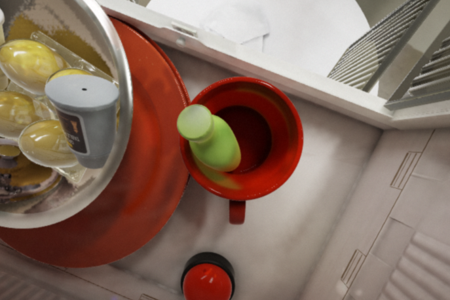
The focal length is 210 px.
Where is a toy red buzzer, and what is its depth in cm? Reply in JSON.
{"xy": [215, 285], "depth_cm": 21.9}
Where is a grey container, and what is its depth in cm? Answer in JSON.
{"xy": [93, 130], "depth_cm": 14.9}
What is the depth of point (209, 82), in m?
0.230
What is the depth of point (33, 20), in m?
0.187
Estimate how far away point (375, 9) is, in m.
1.333
